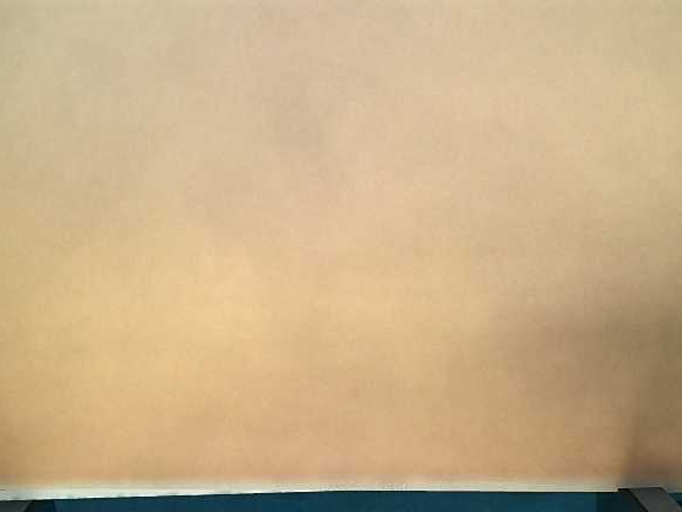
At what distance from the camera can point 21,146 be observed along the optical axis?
0.410ft

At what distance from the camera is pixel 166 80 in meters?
0.124

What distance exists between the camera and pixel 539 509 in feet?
0.562

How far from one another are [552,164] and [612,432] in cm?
4.0

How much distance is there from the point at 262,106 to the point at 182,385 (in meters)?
0.041

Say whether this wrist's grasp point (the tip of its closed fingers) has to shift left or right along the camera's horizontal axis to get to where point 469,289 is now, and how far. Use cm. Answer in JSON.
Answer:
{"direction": "right", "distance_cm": 2.0}

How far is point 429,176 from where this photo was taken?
0.413 ft

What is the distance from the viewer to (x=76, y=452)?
0.131 metres

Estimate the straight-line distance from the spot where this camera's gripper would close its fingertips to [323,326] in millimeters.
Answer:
40

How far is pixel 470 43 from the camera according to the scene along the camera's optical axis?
0.405 feet

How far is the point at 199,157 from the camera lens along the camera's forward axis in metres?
0.125

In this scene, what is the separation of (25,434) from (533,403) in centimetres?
7.4

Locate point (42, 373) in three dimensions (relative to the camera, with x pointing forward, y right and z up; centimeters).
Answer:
(13.0, -4.3, -1.7)

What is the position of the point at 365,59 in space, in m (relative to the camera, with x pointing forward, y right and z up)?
(0.124, 0.003, 0.027)

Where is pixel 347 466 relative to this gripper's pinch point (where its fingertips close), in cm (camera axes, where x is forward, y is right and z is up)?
(-1.7, 0.3, 1.4)

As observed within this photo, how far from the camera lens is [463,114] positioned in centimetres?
12.5

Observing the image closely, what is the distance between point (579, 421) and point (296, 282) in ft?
0.151

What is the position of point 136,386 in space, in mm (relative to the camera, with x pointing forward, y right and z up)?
(130, -29, -19)

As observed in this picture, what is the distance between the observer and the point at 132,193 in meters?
0.126

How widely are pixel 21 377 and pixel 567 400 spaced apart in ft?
0.258

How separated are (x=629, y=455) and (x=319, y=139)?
0.065 m
